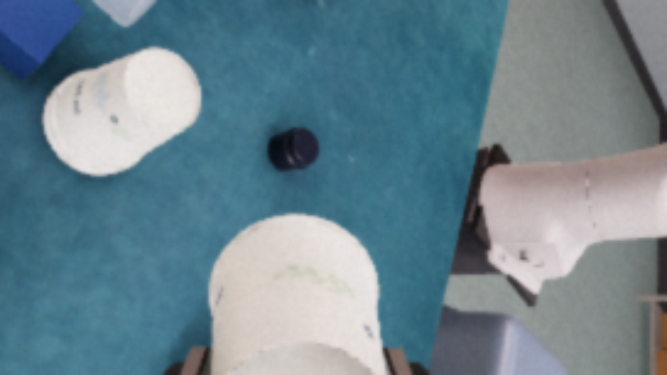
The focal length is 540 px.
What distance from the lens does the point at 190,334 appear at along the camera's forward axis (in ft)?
1.389

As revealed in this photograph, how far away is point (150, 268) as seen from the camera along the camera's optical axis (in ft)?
1.332

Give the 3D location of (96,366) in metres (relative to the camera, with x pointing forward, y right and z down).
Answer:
(0.365, -0.167, 0.125)

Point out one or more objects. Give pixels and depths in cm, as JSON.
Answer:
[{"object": "white paper cup", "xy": [275, 275], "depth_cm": 18.6}]

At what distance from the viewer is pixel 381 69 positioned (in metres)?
0.670

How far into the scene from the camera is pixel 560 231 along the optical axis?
2.454 feet

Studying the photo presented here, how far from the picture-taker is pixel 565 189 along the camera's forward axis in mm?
736

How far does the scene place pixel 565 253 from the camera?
783 mm

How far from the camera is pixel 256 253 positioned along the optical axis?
0.680 ft

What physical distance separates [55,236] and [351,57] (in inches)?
15.40

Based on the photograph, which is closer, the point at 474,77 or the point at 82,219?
the point at 82,219

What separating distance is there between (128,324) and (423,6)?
1.927 ft

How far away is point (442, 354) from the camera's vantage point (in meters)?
0.811

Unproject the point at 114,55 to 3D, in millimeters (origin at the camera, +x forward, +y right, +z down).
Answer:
(408, -172, -103)

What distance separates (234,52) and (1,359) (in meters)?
0.314

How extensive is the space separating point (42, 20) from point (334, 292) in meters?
0.279
